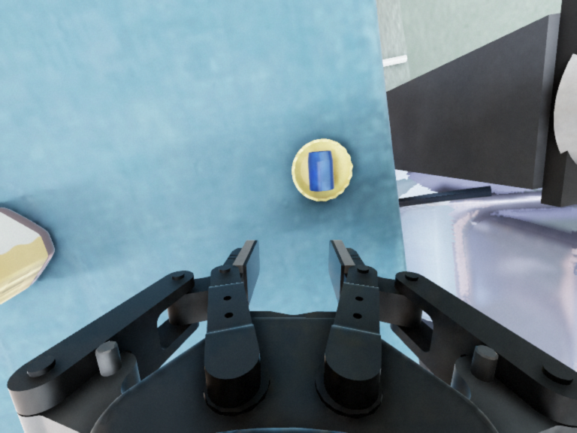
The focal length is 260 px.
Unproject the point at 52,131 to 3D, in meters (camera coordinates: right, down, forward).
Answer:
(-0.172, -0.062, 0.186)

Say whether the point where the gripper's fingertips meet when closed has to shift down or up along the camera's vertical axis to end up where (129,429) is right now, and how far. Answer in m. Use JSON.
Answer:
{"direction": "down", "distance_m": 0.017}

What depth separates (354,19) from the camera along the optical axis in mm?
187

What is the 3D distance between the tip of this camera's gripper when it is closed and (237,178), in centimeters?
9.0

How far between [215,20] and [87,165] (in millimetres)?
143

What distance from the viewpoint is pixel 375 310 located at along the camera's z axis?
0.076 meters

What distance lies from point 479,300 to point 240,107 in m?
0.456

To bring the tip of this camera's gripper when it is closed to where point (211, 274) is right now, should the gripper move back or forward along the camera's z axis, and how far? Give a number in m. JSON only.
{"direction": "back", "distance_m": 0.044}

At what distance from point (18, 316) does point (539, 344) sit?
56.0cm

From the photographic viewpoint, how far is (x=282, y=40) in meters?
0.186

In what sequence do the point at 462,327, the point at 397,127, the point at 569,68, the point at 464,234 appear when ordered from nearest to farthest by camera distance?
the point at 462,327 < the point at 569,68 < the point at 464,234 < the point at 397,127

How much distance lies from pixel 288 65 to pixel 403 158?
1.071 feet

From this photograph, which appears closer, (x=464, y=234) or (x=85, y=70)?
(x=85, y=70)

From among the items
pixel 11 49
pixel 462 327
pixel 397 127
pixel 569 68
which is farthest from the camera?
pixel 397 127

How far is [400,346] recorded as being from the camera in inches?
10.47

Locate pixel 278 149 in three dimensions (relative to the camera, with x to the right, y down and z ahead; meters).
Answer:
(-0.008, -0.054, 0.204)

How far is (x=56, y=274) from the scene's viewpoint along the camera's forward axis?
21.3 centimetres

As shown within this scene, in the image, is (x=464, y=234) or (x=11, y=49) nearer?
(x=11, y=49)

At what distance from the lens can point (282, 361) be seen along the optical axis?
0.065 metres

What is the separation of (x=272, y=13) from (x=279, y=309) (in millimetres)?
239

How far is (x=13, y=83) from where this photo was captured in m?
0.177

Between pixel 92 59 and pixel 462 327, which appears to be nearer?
pixel 462 327

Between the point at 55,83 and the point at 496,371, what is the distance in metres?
0.279

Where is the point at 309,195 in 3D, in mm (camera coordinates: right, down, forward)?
(16, -17, 200)

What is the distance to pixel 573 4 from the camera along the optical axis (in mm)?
192

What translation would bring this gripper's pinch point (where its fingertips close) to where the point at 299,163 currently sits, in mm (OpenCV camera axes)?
(5, -67, 50)

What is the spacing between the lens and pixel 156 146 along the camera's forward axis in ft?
0.641
